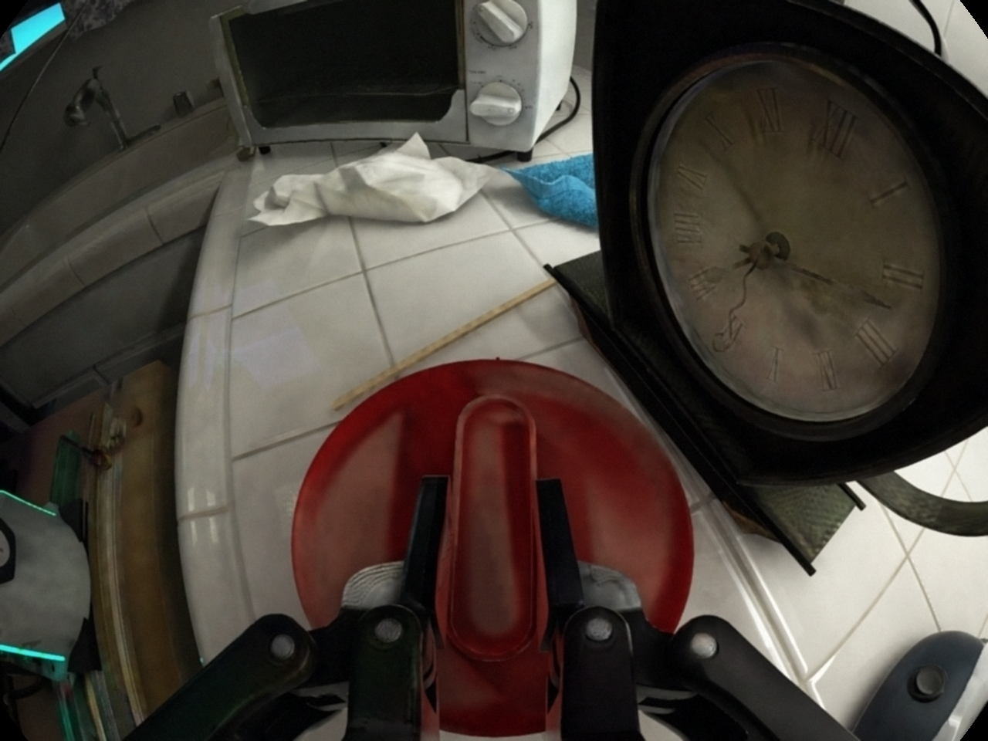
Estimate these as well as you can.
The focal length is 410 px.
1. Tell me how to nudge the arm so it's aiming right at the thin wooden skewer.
Right 0.8 inches and up 0.2 inches
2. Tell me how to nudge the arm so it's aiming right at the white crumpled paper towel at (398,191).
Left 2.7 inches and up 2.6 inches
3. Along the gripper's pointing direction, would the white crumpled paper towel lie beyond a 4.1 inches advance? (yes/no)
Yes
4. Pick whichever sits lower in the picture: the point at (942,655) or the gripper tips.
The point at (942,655)
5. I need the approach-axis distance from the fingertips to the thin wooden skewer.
6.3 inches
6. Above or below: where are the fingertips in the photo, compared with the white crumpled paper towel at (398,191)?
Below
